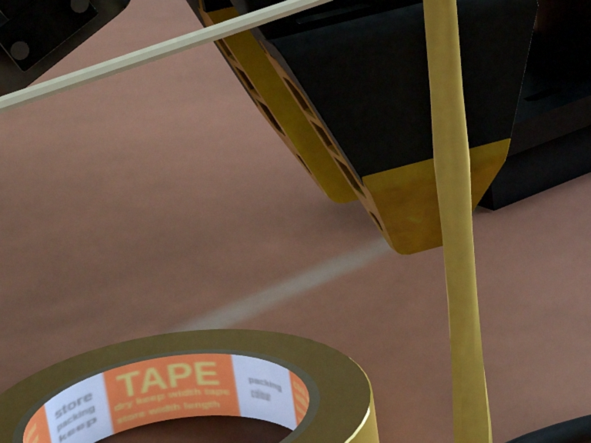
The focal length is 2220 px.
Input: For point (574, 94) and point (295, 408), which is farther from the camera?
Output: Point (574, 94)
Input: Between point (300, 372) and point (295, 408), how far is it? Round it.
Output: 1 centimeter
Input: Based on this photo, what's the distance between point (206, 378) and point (574, 94)? Round it.
Output: 20 centimeters
Input: Between point (559, 93) and point (300, 372), which is nearer the lens?
Output: Point (300, 372)
Input: Tell me the distance from the viewpoint to point (501, 102). Round it.
Output: 50 centimeters
